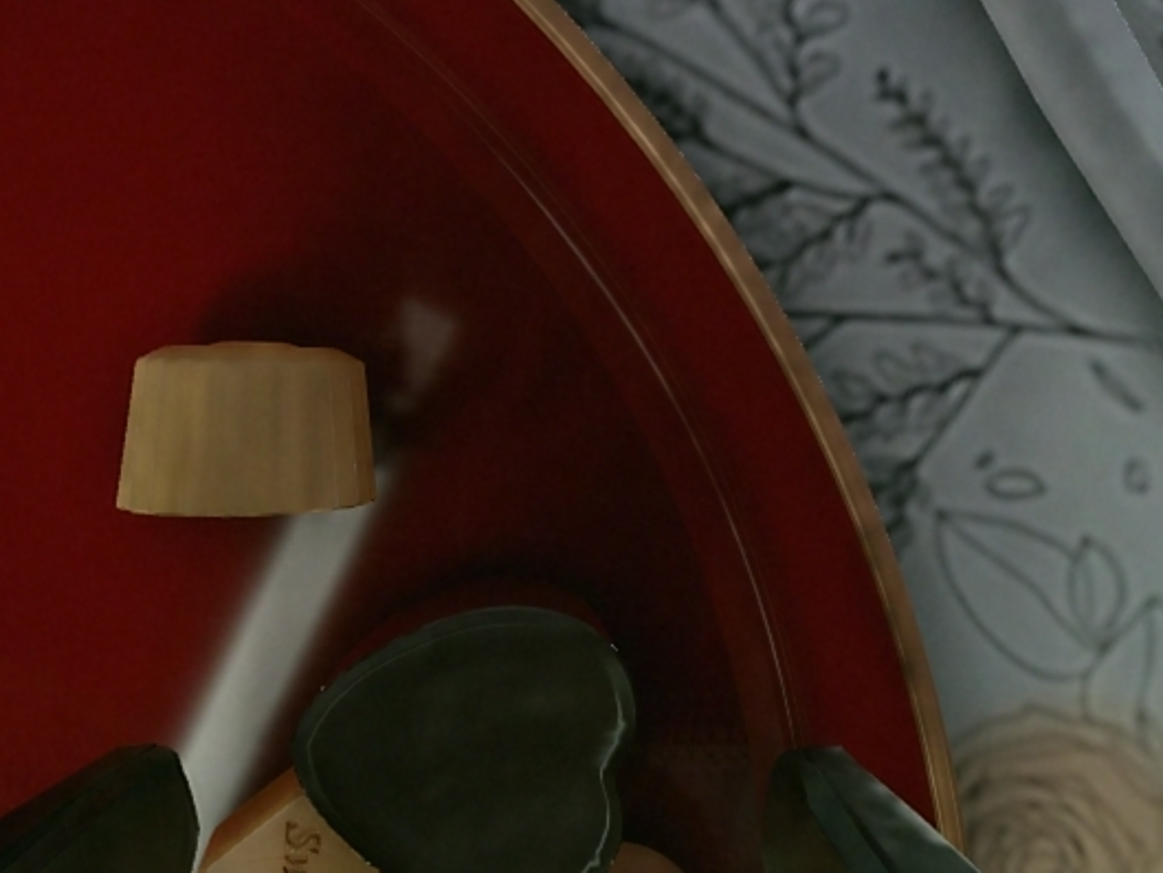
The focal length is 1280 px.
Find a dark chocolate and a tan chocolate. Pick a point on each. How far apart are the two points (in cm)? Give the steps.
Dark chocolate: at (497, 742), depth ≈ 12.9 cm
Tan chocolate: at (181, 421), depth ≈ 12.1 cm
Difference across the image ≈ 4.4 cm
Depth difference = 12.9 − 12.1 = 0.8 cm
Total distance = √(difference across the image² + depth difference²) = √(4.4² + 0.8²) = 4.5 cm
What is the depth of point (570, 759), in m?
0.130
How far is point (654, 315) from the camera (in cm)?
14.0
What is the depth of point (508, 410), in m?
0.143
